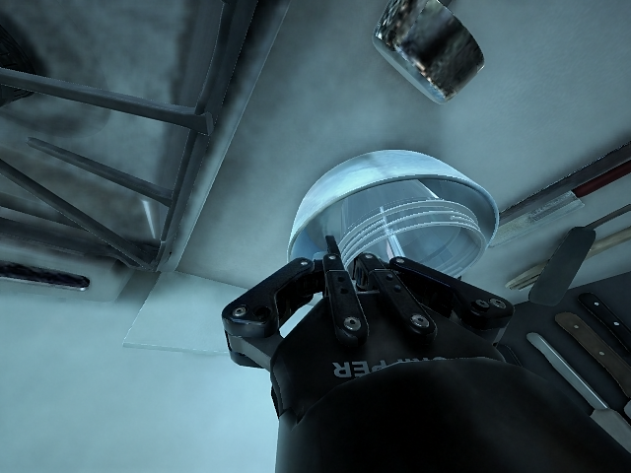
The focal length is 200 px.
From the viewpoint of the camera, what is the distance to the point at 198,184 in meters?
0.176

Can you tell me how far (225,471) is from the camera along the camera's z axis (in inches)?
9.23

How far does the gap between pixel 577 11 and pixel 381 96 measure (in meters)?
0.113

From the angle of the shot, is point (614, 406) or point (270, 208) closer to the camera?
point (270, 208)

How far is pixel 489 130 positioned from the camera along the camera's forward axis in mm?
164

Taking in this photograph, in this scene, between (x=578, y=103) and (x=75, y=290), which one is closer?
(x=578, y=103)

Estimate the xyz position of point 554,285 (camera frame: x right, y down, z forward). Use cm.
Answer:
(34.1, 7.0, 28.2)

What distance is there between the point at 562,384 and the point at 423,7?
0.633 metres

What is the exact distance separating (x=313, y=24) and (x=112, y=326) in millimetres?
365

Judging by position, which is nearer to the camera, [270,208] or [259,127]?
[259,127]

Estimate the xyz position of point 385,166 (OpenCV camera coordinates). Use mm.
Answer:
(45, -45, 128)

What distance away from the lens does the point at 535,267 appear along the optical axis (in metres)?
0.326

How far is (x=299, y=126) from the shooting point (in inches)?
6.14

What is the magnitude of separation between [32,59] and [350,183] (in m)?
0.234

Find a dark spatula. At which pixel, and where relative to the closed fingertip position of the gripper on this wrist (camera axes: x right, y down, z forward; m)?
(570,262), offset (0.337, 0.028, 0.104)

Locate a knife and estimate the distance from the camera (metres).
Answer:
[615,329], 0.337 metres

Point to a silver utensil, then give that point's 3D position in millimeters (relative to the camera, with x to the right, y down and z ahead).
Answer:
[410,46], at (41, -82, 86)

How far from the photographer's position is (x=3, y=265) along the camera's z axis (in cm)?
18.2

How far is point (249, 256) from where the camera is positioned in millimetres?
281

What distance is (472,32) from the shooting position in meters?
0.120

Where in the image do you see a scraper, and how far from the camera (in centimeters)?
(523, 228), 25.0 centimeters
